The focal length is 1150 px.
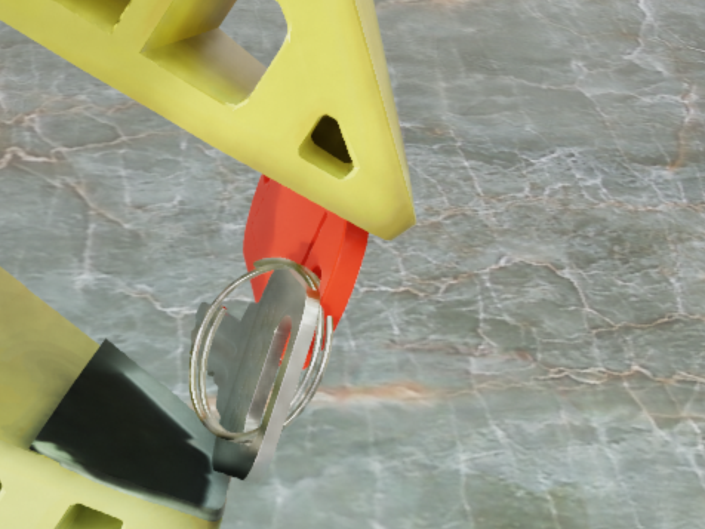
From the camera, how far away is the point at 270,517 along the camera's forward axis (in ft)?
0.764

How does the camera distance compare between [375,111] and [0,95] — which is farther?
[0,95]

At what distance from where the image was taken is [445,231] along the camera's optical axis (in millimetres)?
295

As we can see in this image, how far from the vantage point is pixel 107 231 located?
0.291 meters

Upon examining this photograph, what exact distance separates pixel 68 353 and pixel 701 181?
0.718ft

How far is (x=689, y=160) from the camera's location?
0.318 m

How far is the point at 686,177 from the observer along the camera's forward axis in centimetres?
31.3

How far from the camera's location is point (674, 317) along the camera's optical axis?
276 mm

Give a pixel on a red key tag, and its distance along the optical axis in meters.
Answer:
[277, 231], 0.146 meters

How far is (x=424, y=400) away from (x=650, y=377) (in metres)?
0.053

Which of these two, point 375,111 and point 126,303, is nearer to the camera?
point 375,111

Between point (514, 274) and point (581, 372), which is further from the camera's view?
point (514, 274)

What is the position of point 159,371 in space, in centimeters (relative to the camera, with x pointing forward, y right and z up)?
(25.9, -4.4, -2.4)

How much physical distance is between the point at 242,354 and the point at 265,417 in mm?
17

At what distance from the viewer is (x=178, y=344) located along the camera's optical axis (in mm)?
265

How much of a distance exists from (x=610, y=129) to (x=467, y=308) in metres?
0.084

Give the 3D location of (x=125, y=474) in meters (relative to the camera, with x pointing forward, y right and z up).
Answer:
(0.121, -0.024, -0.022)

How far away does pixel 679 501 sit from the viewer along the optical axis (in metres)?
0.239
